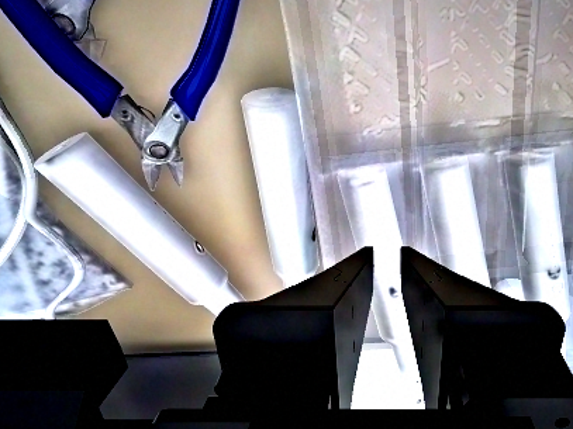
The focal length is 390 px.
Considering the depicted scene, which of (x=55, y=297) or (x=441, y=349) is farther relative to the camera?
(x=55, y=297)

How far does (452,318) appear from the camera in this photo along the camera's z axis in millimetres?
85

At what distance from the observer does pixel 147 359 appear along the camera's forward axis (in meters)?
0.381

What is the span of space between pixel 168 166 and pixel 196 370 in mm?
196

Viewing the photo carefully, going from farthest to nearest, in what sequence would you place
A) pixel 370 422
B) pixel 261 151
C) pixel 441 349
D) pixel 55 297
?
pixel 55 297, pixel 261 151, pixel 441 349, pixel 370 422

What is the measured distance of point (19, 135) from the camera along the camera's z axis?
0.805 ft

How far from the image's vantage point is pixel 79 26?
0.209 meters

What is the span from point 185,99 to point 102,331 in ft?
0.491

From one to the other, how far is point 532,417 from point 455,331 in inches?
0.90

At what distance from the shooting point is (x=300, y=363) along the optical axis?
9.9 cm

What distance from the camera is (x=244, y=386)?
3.83 inches

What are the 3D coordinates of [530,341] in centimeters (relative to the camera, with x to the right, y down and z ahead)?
(5.8, 3.0, 8.3)

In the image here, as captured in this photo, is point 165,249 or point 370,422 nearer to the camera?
point 370,422

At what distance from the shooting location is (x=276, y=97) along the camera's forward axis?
0.208 m

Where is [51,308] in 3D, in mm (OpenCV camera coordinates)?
(-153, 64, 324)

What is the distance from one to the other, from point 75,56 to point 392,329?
23.1 centimetres

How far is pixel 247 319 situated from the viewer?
97 millimetres
